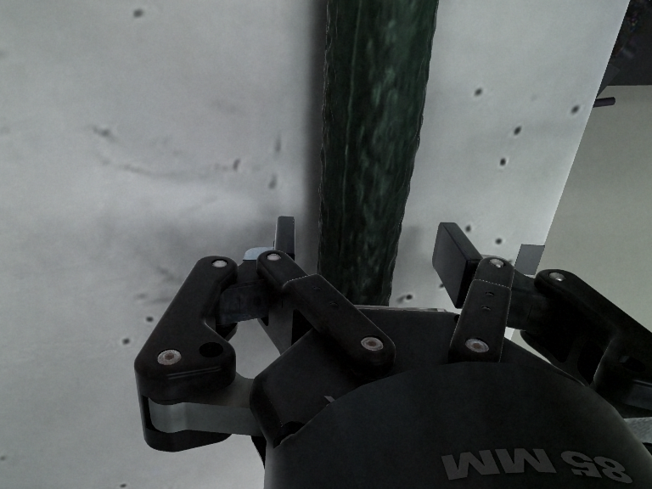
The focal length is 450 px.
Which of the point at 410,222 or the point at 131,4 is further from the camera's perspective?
the point at 410,222

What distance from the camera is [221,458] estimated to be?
0.300 m

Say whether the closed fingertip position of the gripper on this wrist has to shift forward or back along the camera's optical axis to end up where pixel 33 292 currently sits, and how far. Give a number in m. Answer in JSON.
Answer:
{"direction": "forward", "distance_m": 0.024}

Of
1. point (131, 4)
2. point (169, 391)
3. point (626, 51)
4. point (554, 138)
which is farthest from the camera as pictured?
point (626, 51)

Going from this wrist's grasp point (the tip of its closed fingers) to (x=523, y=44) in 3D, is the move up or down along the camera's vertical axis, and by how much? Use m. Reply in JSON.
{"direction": "up", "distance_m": 0.080}

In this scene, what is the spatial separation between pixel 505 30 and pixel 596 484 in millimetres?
185

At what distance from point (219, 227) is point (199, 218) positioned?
11 millimetres

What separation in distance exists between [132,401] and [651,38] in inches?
29.89

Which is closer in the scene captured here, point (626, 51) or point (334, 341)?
point (334, 341)

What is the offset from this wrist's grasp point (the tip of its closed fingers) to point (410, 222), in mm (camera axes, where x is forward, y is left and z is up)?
(20, -25, 7)

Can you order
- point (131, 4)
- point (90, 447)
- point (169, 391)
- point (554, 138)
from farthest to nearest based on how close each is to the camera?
point (90, 447), point (554, 138), point (131, 4), point (169, 391)

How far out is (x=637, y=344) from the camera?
5.01 inches

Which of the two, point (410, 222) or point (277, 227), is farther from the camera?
point (410, 222)

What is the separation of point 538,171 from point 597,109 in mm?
679

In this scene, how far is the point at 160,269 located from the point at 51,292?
6.3 centimetres

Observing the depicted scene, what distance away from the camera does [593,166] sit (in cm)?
82.4

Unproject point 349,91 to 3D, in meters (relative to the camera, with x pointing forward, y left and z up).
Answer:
(0.165, -0.008, 0.055)

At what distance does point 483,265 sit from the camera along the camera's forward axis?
16.2cm

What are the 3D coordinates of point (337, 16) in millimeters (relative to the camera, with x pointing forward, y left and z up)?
(160, -4, 80)

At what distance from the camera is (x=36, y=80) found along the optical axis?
0.190 m

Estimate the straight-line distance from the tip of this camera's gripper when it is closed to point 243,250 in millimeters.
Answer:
64

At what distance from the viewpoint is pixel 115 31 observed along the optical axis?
0.603 feet

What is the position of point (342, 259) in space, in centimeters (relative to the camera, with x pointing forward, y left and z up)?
(19.6, -0.7, -0.6)

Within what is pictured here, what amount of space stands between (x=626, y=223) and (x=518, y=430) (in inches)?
38.12

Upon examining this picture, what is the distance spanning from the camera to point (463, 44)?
0.644 ft

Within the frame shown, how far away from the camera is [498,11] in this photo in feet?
0.629

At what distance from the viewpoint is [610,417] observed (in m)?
0.077
